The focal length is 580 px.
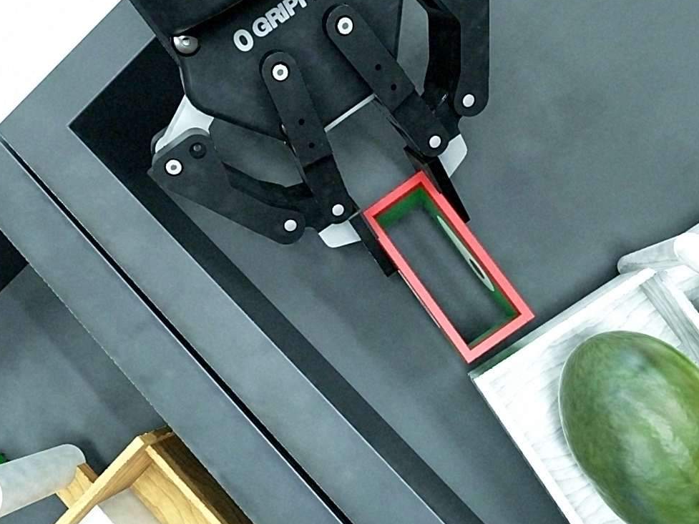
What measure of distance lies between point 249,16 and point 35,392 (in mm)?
232

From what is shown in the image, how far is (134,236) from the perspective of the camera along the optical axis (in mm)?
231

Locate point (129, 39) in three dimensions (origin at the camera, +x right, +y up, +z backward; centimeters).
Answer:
(-9.3, 9.3, -24.2)

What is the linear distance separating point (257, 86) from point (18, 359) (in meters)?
0.215

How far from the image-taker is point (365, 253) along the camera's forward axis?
0.954 ft

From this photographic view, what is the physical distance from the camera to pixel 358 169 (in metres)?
0.297

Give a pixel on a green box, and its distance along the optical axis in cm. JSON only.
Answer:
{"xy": [446, 217], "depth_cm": 23.5}

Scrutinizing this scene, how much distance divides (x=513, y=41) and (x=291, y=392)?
0.683ft

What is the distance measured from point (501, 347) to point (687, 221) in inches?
4.17

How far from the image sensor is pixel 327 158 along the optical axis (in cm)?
20.8

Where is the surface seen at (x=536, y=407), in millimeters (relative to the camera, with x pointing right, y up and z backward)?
(87, -68, -268)

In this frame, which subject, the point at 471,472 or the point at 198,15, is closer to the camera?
the point at 198,15

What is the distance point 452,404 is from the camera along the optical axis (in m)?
0.277

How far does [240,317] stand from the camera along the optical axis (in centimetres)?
22.2

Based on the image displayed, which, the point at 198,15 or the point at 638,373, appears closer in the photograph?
the point at 198,15

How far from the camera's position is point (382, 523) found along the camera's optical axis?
207 mm

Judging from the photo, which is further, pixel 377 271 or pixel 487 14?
pixel 377 271

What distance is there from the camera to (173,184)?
19.6 centimetres
